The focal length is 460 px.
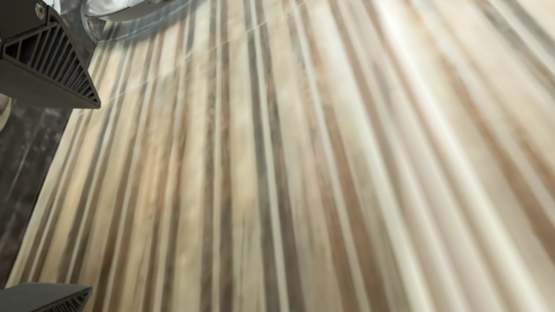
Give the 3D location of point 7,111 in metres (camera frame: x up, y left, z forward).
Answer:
(0.048, 0.289, 0.491)

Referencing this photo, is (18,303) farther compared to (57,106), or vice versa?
(57,106)

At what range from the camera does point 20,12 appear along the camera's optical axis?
0.434 feet

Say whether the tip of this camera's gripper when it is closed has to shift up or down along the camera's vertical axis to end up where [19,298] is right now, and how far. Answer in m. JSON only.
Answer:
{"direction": "down", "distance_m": 0.032}

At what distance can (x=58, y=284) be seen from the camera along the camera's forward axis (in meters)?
0.18

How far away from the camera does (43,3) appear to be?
0.472 ft

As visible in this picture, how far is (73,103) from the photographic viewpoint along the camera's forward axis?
0.18 m

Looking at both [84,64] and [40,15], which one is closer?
[40,15]

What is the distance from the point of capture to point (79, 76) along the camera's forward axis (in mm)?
169

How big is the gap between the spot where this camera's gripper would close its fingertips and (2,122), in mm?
355

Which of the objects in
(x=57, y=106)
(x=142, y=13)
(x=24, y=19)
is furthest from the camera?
(x=142, y=13)

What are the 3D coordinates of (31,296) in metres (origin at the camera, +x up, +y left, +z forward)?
(-0.048, 0.084, 0.157)

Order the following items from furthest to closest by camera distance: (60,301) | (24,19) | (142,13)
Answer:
(142,13), (60,301), (24,19)

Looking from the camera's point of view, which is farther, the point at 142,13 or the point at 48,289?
the point at 142,13

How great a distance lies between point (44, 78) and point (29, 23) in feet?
0.06

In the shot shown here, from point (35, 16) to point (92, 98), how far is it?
4.4cm

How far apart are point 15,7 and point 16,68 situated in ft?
0.06

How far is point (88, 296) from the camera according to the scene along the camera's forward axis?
0.18 m

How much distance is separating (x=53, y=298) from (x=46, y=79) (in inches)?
2.88

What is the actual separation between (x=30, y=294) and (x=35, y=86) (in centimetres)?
7.2

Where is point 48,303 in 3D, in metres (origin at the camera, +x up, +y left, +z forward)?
(-0.048, 0.074, 0.149)

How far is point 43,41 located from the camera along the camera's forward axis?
14.5 cm

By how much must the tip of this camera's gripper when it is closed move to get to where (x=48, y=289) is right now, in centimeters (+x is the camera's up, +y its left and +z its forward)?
(-3.3, -0.1, -2.4)

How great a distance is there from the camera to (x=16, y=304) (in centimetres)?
14.6

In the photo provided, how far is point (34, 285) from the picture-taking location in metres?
0.17

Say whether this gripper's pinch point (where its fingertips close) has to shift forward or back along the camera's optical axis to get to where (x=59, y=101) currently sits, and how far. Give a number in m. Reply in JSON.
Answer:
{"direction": "back", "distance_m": 0.019}
